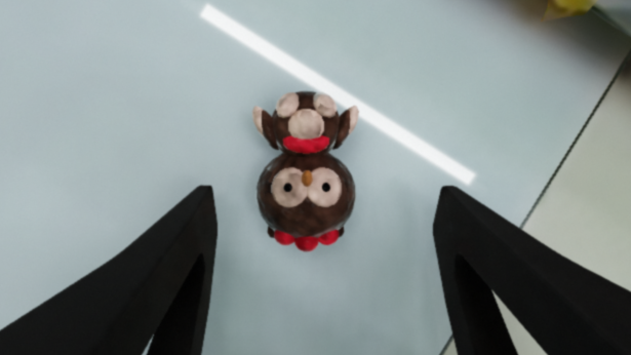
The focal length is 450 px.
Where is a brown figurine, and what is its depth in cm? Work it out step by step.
Position in the image: (312, 181)
Edges: (305, 90), (305, 252)
Apparent size = 252 − 90 = 162 px
Actual size ≈ 3.7 cm
Depth = focal length × actual size / apparent size = 450 × 3.7 / 162 = 10.3 cm
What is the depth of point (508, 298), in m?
0.070
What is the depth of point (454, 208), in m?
0.091
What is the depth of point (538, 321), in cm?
6.2
